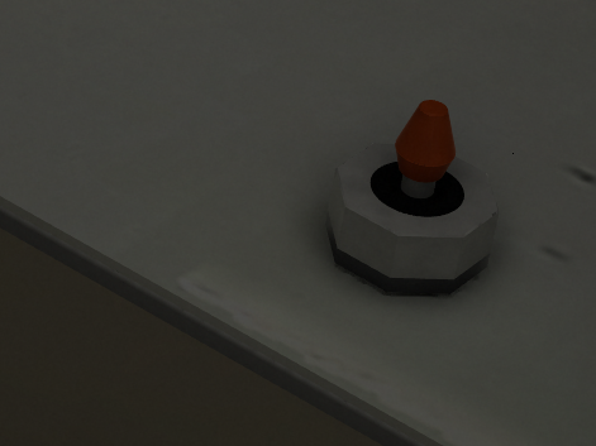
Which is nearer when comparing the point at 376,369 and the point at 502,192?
the point at 376,369

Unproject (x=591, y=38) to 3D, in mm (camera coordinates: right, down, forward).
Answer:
(59, -37, 648)

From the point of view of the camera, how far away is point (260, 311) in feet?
1.834

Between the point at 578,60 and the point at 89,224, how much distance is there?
4.73 inches

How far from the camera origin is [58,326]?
554 mm

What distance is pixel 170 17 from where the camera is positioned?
2.073 feet

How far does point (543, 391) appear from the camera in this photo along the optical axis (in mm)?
552

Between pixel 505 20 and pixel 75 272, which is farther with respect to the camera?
pixel 505 20

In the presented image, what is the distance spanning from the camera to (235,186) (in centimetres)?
58.8

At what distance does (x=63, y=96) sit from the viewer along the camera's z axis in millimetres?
604

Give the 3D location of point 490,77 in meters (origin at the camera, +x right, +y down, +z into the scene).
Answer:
(0.038, -0.029, 0.630)

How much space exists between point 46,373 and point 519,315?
0.086 metres

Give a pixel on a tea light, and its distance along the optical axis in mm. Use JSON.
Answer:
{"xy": [419, 220], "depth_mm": 564}

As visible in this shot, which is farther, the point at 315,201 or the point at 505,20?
the point at 505,20

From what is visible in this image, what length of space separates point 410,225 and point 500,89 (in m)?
0.073

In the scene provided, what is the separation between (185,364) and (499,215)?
75mm

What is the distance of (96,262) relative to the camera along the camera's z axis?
56.8cm

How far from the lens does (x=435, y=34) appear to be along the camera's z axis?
640mm
